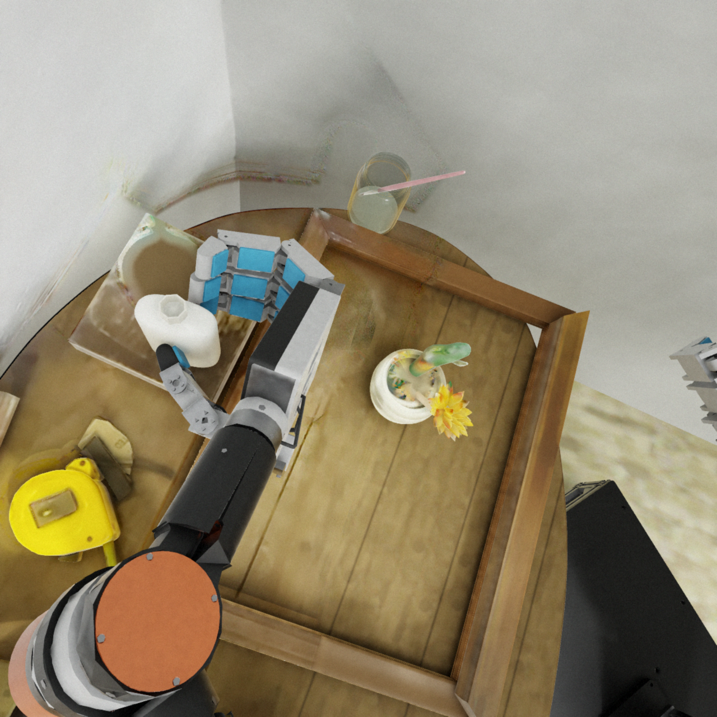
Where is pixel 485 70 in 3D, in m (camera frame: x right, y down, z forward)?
(0.183, -0.416, 0.767)

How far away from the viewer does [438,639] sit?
626 millimetres

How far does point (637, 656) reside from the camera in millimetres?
1066

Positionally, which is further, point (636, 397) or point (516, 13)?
point (636, 397)

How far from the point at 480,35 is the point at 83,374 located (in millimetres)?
677

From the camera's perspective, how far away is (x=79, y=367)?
0.633 meters

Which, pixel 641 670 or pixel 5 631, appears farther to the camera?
pixel 641 670

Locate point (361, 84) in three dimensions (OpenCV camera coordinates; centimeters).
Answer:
(0.4, -45.7, 88.7)

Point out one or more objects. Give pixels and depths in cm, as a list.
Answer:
- cream pot [415,388]: 63.1 cm
- yellow tape measure [42,524]: 54.0 cm
- small sandpaper scrap [106,436]: 61.5 cm
- white glue bottle [177,324]: 45.1 cm

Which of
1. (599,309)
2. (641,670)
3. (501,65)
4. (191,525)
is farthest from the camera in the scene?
(599,309)

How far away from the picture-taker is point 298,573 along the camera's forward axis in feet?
2.023

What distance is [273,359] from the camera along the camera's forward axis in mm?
363

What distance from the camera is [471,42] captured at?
734mm

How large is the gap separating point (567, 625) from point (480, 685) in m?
0.602

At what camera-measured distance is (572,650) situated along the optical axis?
1044 mm

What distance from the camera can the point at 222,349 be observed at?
0.578 meters

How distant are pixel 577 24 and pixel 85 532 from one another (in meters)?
0.815

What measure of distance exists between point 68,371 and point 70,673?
44.6 cm
